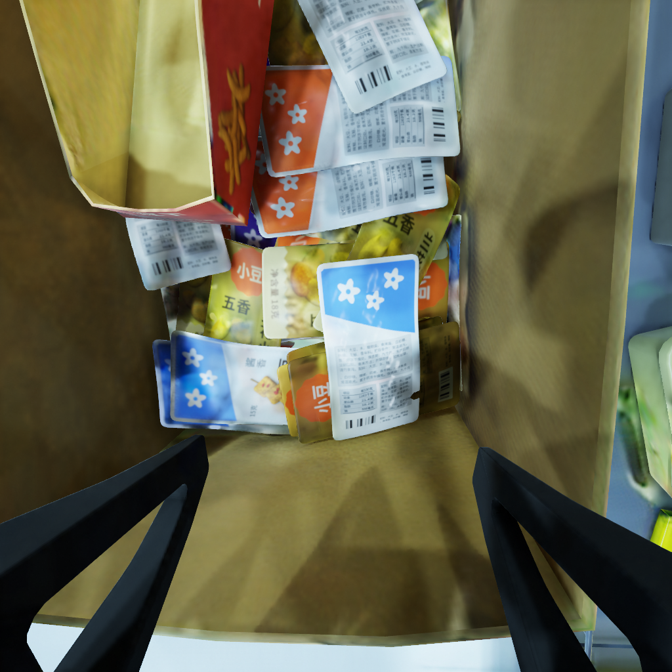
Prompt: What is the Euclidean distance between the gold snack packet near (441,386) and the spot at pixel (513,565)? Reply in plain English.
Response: My estimate is 17.8 centimetres.

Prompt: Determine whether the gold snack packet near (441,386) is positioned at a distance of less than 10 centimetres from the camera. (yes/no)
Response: No.

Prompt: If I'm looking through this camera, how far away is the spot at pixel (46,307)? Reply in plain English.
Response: 18.1 centimetres, roughly.

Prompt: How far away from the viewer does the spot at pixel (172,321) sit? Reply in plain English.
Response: 26.8 centimetres.

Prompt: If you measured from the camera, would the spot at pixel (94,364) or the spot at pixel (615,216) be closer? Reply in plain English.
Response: The spot at pixel (615,216) is nearer the lens.

